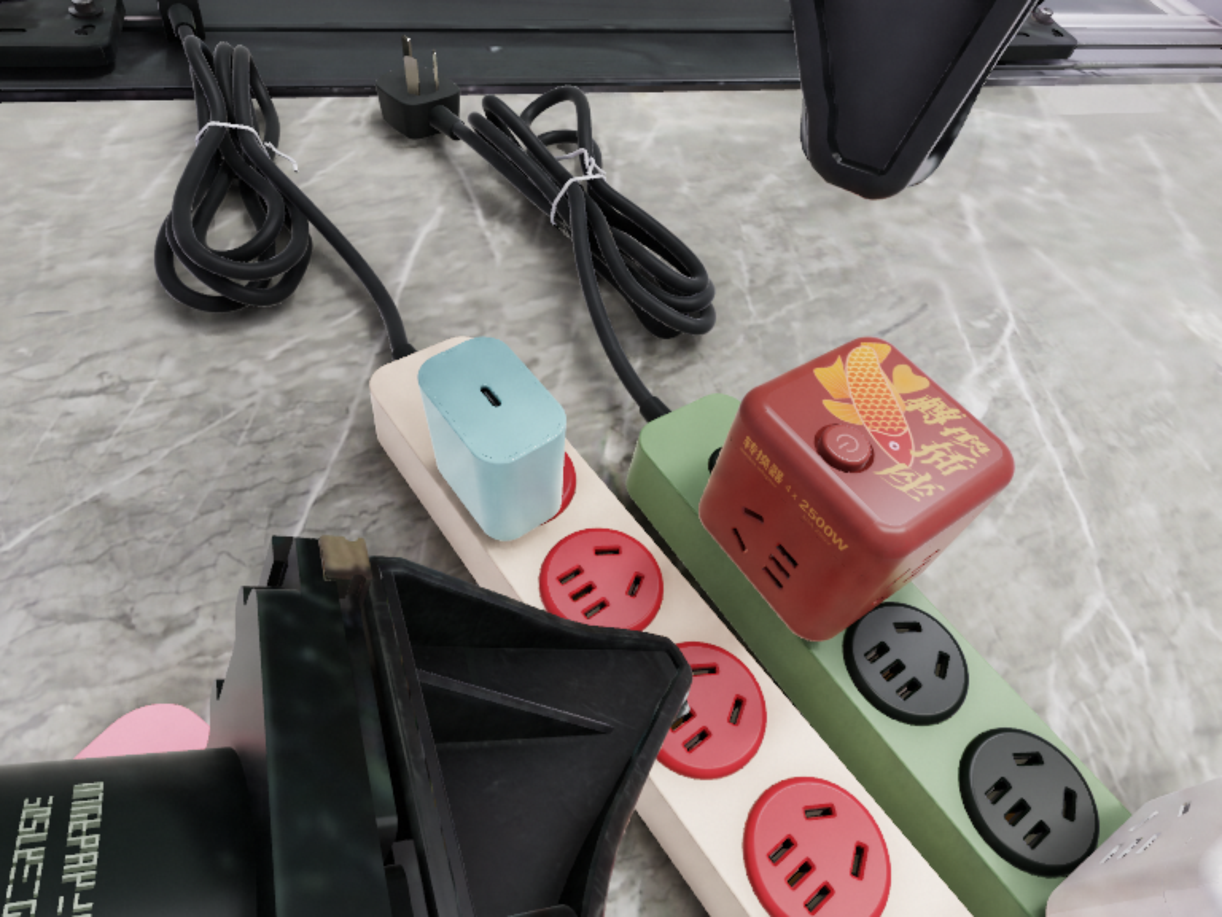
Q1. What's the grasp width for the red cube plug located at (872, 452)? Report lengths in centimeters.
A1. 7.5

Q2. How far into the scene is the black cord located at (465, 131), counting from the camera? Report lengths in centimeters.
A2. 37.4

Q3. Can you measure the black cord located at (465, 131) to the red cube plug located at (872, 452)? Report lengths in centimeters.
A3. 28.2

